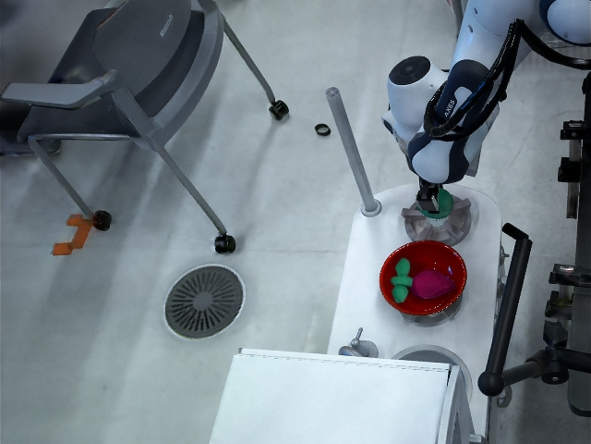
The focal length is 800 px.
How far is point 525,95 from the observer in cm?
231.6

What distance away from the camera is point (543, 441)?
5.705 ft

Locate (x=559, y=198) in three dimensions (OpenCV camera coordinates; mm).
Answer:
(684, -61, 2086)

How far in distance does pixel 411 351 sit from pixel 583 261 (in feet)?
1.39

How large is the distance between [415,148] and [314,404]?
1.407 feet

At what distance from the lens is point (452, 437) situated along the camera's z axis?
96.5 cm

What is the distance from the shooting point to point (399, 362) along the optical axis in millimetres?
1046

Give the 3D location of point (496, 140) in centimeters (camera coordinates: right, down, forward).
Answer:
(56.2, -22.9, 225.1)

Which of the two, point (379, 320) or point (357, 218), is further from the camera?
point (357, 218)

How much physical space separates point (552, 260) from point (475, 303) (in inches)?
23.08

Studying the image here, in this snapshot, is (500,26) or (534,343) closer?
(500,26)

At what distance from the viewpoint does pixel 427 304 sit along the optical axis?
148.2 cm

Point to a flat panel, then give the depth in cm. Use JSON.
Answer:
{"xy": [454, 419], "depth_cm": 98.3}

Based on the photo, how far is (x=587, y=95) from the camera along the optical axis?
1302mm

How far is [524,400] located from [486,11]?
106.1 centimetres

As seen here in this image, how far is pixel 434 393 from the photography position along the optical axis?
1.01 meters

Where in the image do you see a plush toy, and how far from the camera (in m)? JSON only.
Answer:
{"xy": [428, 290], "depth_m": 1.456}

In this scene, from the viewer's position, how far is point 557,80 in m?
2.32

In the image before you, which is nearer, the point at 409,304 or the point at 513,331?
the point at 409,304
